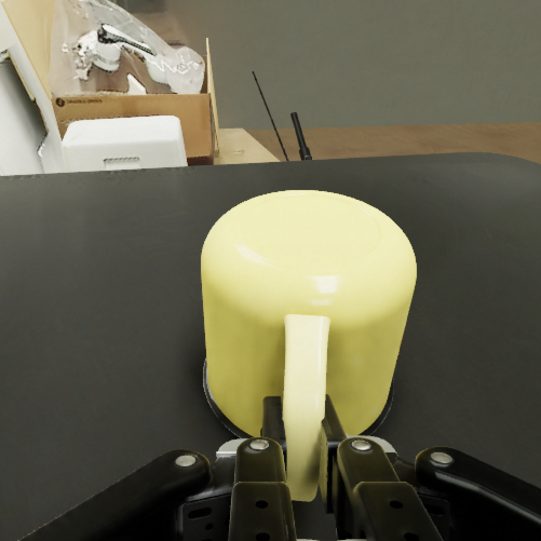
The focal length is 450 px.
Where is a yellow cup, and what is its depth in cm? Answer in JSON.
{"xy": [329, 279], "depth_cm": 15.2}
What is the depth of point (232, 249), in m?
0.166
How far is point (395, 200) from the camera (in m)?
0.381
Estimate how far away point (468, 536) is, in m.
0.112
